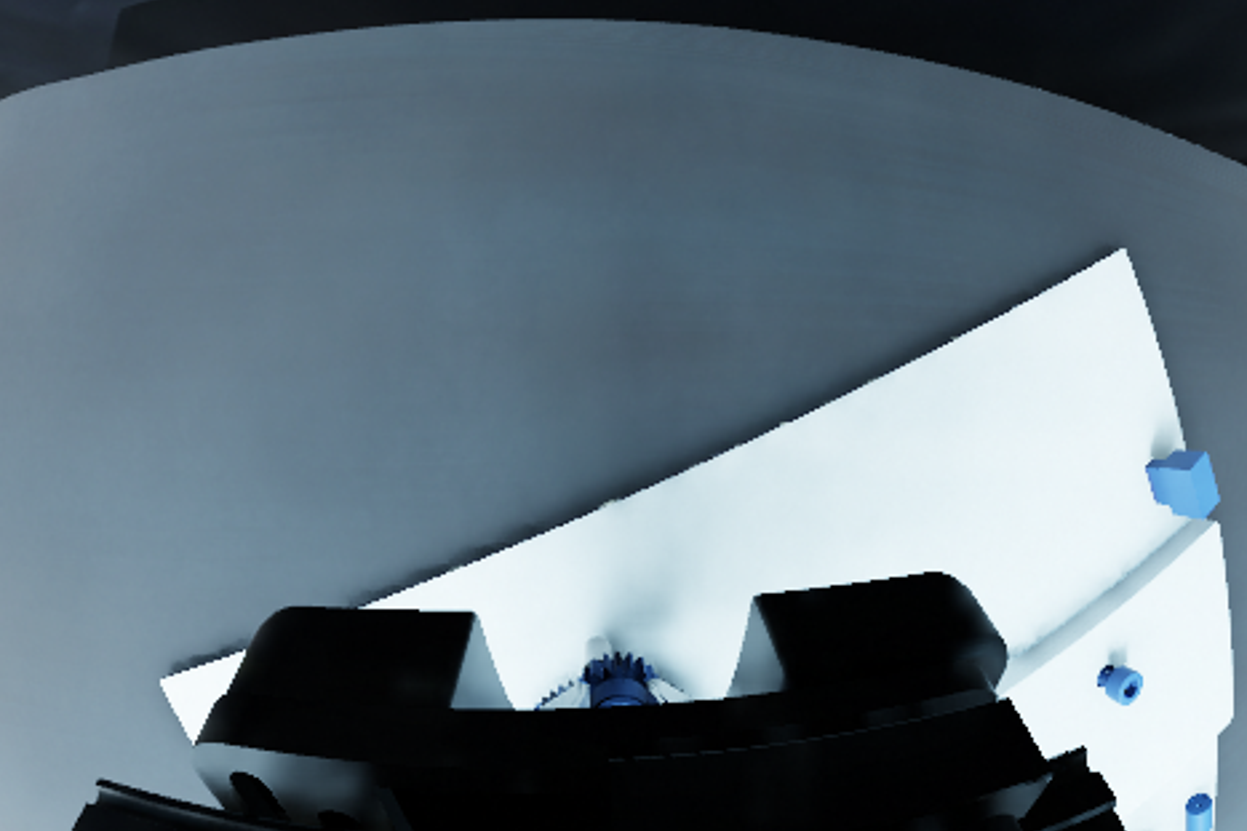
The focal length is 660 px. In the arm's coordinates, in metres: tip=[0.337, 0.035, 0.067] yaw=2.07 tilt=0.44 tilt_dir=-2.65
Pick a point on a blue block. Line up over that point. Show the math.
Blue block: at (1181, 482)
Spot straight below the gripper: (612, 648)
Offset right in the image ≈ 0.199 m
Offset up in the image ≈ 0.034 m
Image right, in the arm's axes = (cos(yaw), sin(yaw)) = (cos(2.07), sin(2.07)) = (-0.479, 0.878)
Image up, in the arm's axes = (-sin(yaw), cos(yaw)) = (-0.878, -0.479)
Move = offset right × image right + offset up × image up = 0.199 × (-0.479, 0.878) + 0.034 × (-0.878, -0.479) = (-0.125, 0.158) m
Target = tip + move = (0.337, 0.035) + (-0.125, 0.158) = (0.212, 0.193) m
Length of the move = √((-0.125)² + 0.158²) = 0.201 m
Lined up already (within 0.02 m)? 0.201 ≥ 0.02, so no
